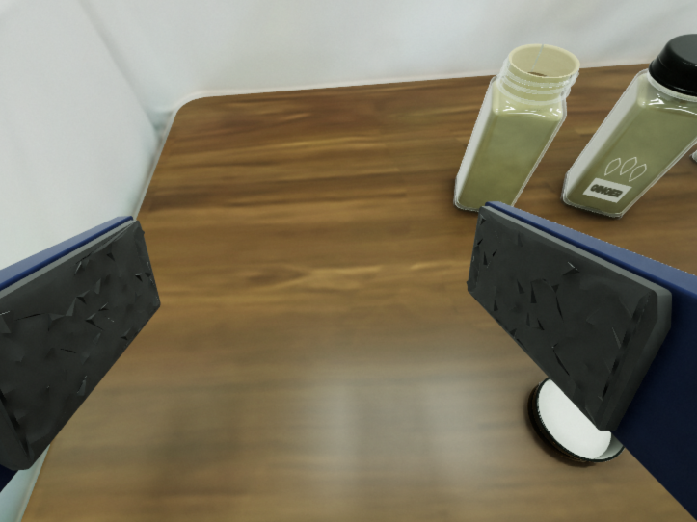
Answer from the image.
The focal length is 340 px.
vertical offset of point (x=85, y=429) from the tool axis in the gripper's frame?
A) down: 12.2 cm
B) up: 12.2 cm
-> A)
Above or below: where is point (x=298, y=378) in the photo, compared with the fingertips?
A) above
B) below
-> B)
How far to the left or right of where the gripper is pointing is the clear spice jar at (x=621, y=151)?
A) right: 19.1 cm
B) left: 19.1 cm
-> A)
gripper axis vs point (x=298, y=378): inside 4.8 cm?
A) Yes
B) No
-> B)
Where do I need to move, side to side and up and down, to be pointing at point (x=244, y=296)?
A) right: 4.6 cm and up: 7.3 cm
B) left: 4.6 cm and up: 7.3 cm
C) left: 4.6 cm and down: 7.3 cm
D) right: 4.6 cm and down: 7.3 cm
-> C)
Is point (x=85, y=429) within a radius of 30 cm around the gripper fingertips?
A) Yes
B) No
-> A)
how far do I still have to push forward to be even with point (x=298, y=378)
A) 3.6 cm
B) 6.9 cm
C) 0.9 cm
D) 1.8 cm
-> B)
